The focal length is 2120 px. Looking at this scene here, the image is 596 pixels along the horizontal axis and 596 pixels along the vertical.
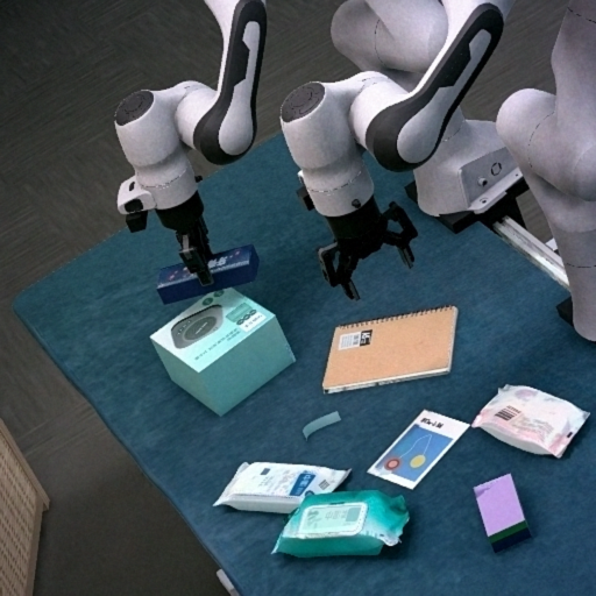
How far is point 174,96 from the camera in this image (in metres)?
3.312

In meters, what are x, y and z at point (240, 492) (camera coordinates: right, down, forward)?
(-0.088, 0.299, 3.252)

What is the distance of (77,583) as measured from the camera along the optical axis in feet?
14.537

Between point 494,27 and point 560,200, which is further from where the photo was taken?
point 560,200

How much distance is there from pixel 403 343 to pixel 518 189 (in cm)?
39.5

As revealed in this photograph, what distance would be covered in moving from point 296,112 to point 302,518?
631 millimetres

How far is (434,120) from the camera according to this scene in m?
2.844

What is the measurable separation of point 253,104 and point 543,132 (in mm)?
481

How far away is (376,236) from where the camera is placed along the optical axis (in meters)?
3.013

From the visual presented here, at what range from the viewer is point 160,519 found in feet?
14.748

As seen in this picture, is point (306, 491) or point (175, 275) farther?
point (175, 275)

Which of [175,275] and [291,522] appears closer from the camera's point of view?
[291,522]

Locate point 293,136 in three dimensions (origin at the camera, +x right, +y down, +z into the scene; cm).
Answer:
(-0.6, -21.9, 287.9)

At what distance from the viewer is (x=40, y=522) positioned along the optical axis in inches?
180.33

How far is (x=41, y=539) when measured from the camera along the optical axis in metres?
4.583

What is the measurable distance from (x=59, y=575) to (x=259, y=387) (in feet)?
3.815

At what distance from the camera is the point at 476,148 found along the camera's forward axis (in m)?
3.603

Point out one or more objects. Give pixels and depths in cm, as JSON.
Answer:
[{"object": "green wet wipes pack", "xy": [348, 516], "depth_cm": 309.1}, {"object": "green box", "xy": [254, 343], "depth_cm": 345.0}, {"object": "white tissue pack", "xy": [536, 425], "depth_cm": 313.1}, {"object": "dark blue long box", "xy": [241, 272], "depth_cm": 345.7}, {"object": "brown spiral notebook", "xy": [412, 339], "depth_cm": 343.3}]
